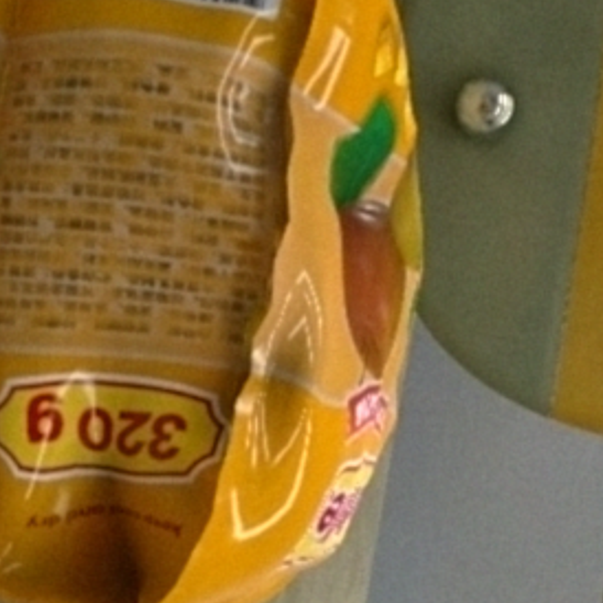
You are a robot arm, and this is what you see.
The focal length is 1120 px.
1. What depth would a depth sensor at the camera report for the spot at (401, 84), in centimetres? Reply in plain English.
About 21.4 cm from the camera.
2. In terms of depth, which comes first from the camera: the spot at (159, 432) or the spot at (412, 130)? Reply in plain English.
The spot at (159, 432), it seems.
3. So how far away from us is the spot at (498, 47) in this picture, in centimetres? Reply in plain English.
40.9 cm.
4. Estimate how far from the lens the spot at (86, 49) is. Report lengths in centimetres. Reply in plain English.
About 17.4 cm from the camera.
5. Which lies at a shorter distance from the camera: the spot at (359, 489) or the spot at (229, 315)? Reply in plain English.
That's the spot at (229, 315).
6. The spot at (159, 432) from the spot at (401, 84), distance, in centimetres? Reply in plain English.
It comes to 8.3 cm.
